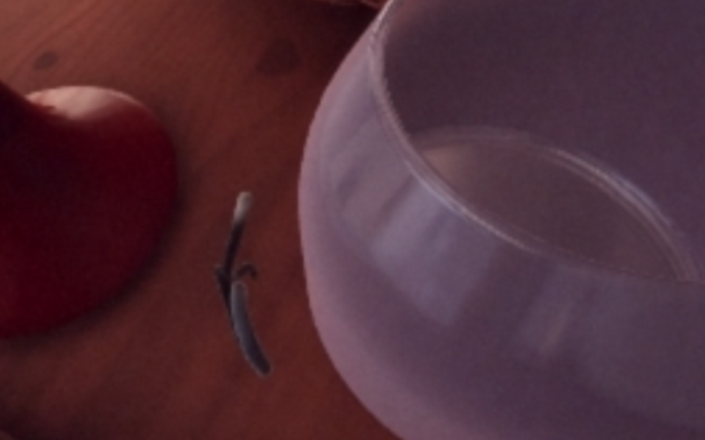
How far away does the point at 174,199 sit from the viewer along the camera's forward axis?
0.132m

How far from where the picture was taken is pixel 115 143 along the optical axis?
0.128 metres

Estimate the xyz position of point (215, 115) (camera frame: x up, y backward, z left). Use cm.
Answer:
(3.1, -14.9, 4.1)

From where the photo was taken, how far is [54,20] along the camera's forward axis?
166 millimetres

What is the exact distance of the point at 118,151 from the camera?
127 millimetres

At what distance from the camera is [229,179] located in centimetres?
13.9

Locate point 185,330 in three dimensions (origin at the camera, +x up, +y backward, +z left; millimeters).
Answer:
(-25, -121, 39)

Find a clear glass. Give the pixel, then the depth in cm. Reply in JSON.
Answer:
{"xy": [597, 310], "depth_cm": 5.8}

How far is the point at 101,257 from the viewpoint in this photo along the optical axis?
0.118 meters

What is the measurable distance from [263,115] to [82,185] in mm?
55

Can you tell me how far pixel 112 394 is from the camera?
0.371 feet

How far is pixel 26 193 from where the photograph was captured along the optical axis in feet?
0.353
